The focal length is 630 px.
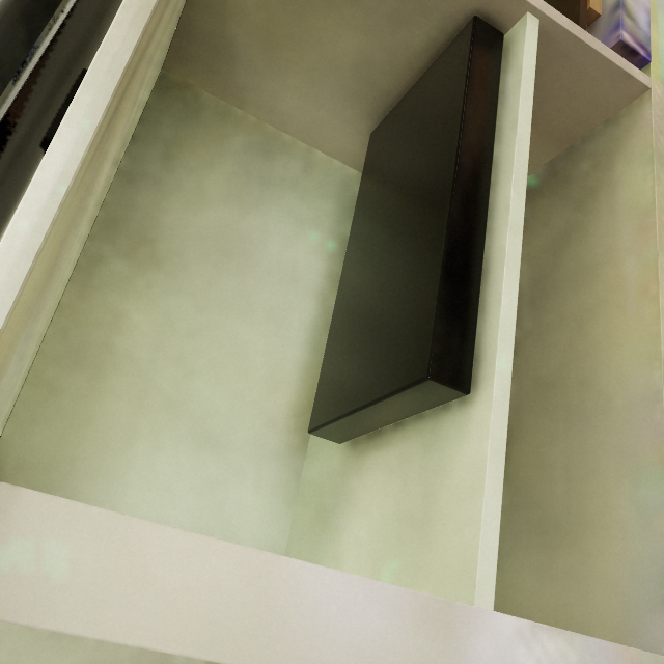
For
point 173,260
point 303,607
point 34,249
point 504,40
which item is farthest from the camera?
point 173,260

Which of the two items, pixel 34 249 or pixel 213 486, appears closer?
pixel 34 249

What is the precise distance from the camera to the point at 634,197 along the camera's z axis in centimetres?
61.4

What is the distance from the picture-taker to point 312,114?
77.4cm

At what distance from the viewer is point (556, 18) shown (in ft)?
1.99

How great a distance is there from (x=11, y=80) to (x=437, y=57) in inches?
17.31

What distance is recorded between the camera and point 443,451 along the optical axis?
46.0 centimetres

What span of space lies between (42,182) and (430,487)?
0.32 metres

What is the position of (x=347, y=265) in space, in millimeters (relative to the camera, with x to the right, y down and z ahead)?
(16, -70, 665)

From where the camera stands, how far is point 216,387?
0.66m

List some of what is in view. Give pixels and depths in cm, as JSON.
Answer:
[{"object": "black media player", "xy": [424, 188], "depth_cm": 55.7}]

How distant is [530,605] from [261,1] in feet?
2.07

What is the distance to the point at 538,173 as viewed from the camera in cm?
77.8

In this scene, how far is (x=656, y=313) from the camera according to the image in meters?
0.54

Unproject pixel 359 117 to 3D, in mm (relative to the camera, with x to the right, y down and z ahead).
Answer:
(33, -259, 764)

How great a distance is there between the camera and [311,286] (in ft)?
2.49

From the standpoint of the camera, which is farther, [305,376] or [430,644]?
[305,376]

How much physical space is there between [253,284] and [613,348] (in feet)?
1.25
